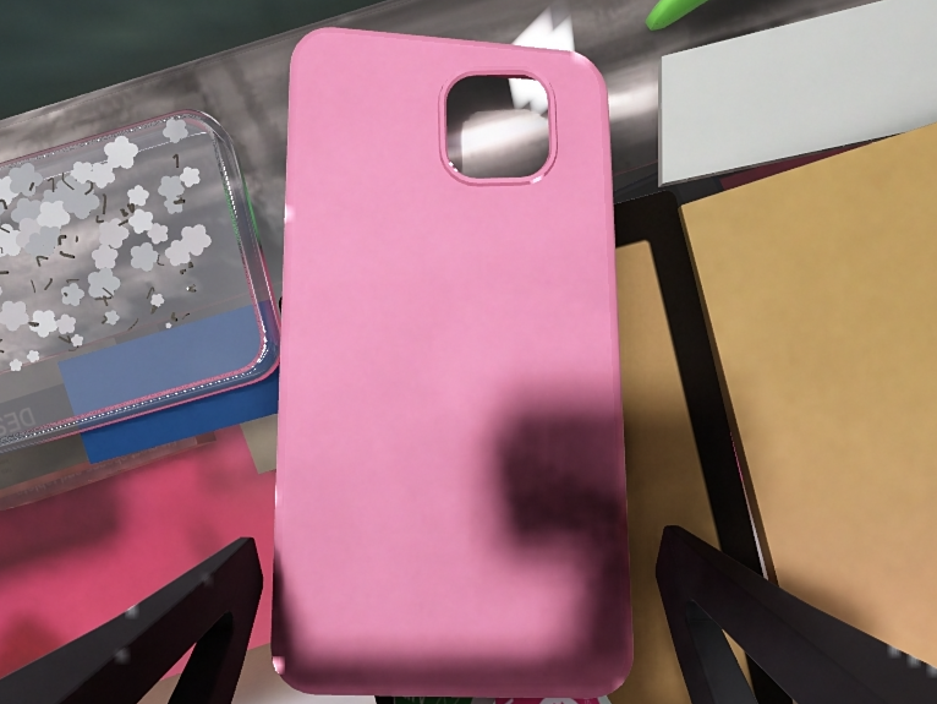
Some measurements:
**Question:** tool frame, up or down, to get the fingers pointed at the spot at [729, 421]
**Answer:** up

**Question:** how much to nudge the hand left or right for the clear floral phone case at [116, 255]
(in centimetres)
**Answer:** 8.1 left

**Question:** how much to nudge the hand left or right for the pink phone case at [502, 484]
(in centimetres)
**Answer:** 1.0 right

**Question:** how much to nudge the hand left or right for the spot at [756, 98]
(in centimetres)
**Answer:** 7.9 right

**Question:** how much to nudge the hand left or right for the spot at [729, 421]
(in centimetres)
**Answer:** 7.0 right

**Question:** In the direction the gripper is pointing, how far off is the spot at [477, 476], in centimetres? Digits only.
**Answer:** 1.0

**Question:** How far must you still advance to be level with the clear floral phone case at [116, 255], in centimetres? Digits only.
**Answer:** 3.8

